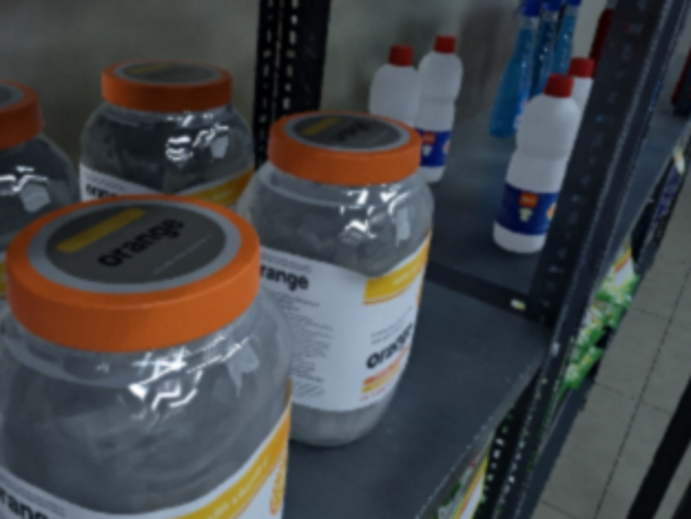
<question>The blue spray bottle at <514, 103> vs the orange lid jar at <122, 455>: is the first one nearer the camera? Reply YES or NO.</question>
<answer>NO</answer>
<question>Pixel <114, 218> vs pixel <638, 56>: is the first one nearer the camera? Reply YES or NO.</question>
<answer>YES</answer>
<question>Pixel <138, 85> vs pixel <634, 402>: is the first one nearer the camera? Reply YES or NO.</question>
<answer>YES</answer>
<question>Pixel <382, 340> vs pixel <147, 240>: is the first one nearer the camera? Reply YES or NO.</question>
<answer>NO</answer>
